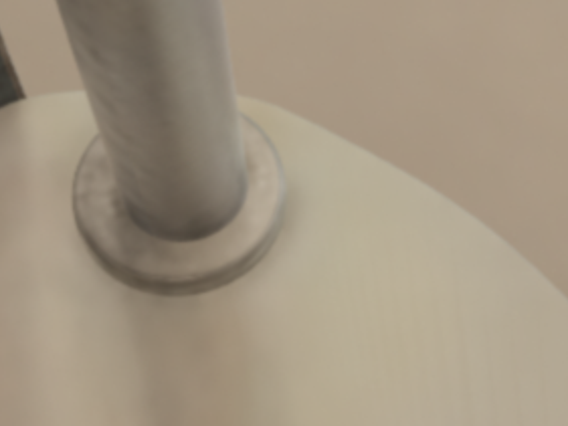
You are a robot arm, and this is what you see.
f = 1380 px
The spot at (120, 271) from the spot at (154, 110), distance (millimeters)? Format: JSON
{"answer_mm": 51}
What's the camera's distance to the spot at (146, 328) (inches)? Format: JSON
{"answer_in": 10.2}
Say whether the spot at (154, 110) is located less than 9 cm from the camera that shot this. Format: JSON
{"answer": false}
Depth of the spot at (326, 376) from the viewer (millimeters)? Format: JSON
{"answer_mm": 254}
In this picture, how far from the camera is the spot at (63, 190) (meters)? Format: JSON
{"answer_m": 0.274}
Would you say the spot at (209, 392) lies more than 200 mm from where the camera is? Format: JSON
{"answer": true}
